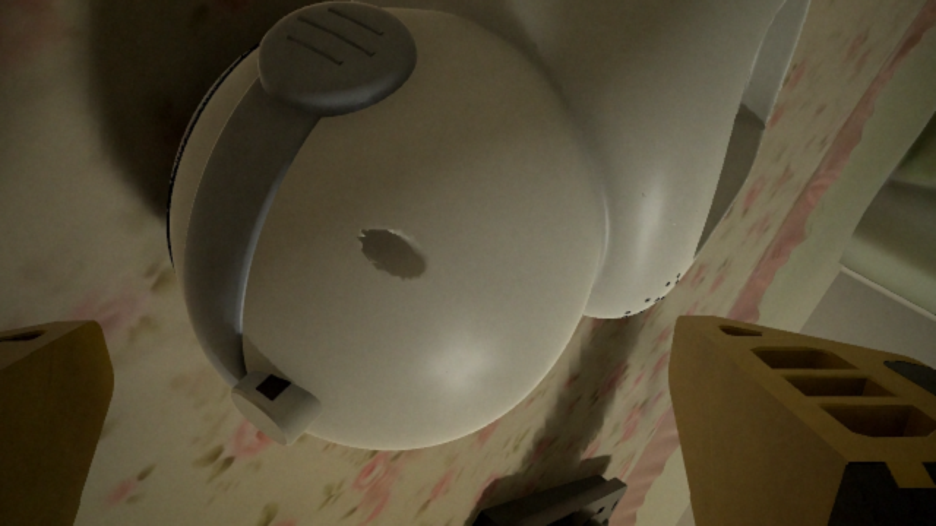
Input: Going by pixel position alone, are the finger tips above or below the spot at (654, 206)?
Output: Below
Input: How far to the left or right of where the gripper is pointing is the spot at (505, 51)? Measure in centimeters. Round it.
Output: 2 cm to the right
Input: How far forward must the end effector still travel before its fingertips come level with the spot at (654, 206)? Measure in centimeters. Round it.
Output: 4 cm
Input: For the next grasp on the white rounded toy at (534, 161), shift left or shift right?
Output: Right
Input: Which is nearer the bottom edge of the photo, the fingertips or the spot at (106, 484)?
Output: The spot at (106, 484)
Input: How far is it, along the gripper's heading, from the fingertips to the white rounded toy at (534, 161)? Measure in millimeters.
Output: 24 mm
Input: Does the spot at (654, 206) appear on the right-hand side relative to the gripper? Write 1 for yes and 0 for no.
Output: 1
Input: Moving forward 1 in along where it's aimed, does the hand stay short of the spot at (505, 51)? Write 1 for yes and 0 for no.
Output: 1
